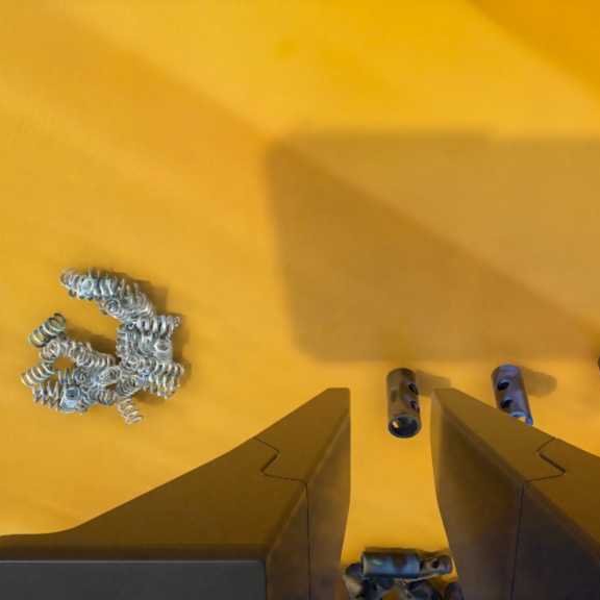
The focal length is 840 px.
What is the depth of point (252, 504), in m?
0.084
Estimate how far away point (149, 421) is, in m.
0.236
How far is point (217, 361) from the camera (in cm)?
22.3
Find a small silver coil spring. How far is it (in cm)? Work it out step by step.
Location: (41, 327)
Edges: (32, 344), (63, 317)
Apparent span = √((63 − 32)² + (344 − 317)²) = 41 px
Real span ≈ 1.1 cm
Distance from the camera = focal length × real span / apparent span = 840 × 1.1 / 41 = 22.5 cm
